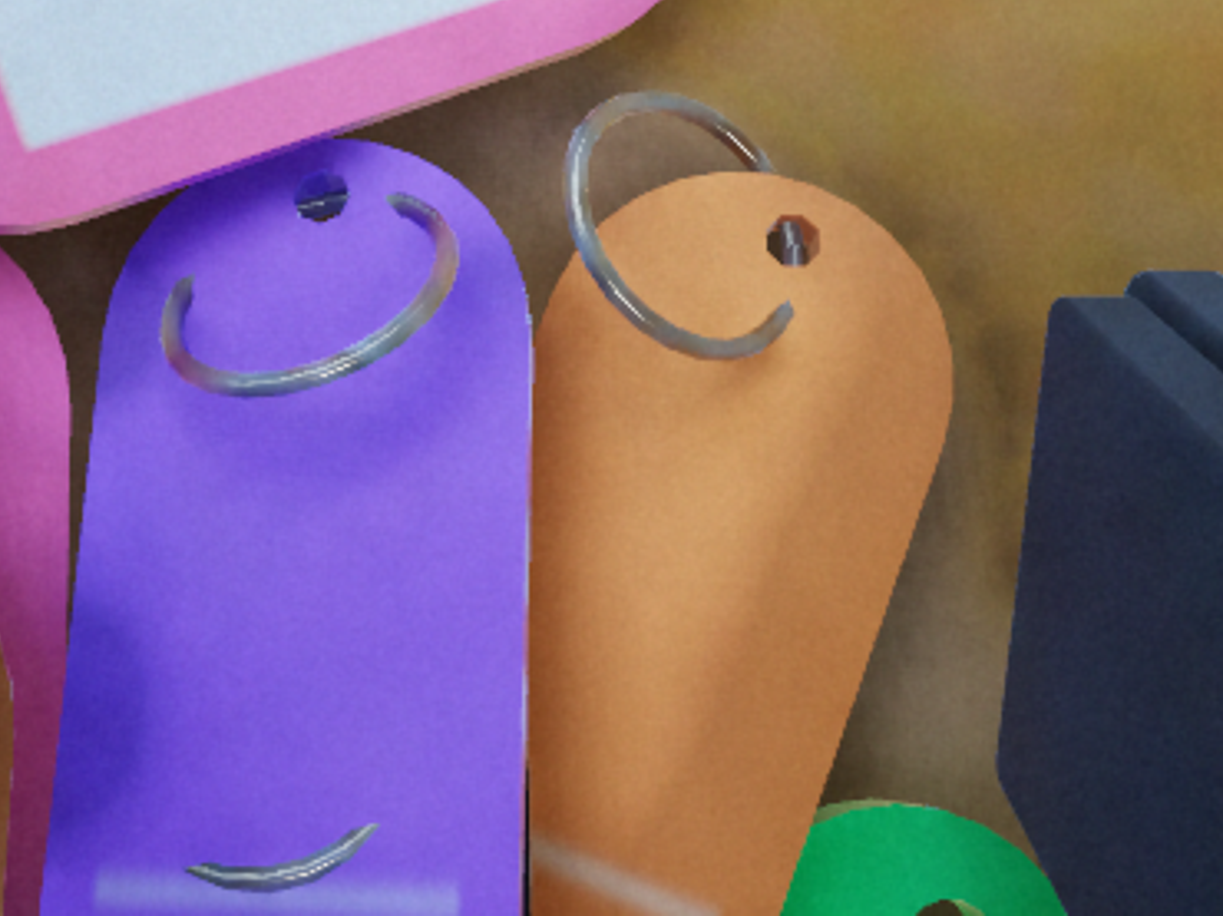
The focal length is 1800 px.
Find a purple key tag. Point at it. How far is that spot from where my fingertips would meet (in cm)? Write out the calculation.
Where the fingertips would meet: at (485, 539), depth ≈ 7.6 cm
Purple key tag: at (388, 600), depth ≈ 8.2 cm
Ahead = object depth - fingertip depth = 8.2 - 7.6 = 0.6 cm
Right of the fingertips ≈ -0.4 cm
Down from the fingertips ≈ 0.4 cm
Straight-line distance = √(ahead² + right² + down²) = √(0.6² + (-0.4)² + 0.4²) = 0.8 cm
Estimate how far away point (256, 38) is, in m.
0.09
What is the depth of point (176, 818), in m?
0.08
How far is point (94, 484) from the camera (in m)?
0.09
